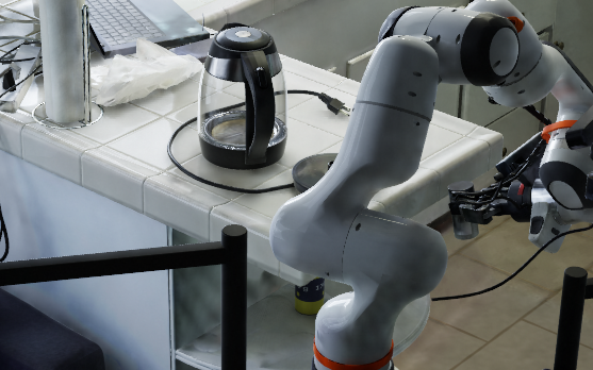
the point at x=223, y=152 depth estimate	9.8 feet.
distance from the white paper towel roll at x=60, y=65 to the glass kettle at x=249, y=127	1.3 feet.
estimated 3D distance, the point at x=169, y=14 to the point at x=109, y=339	2.4 feet.
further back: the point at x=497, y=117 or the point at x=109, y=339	The point at x=497, y=117.
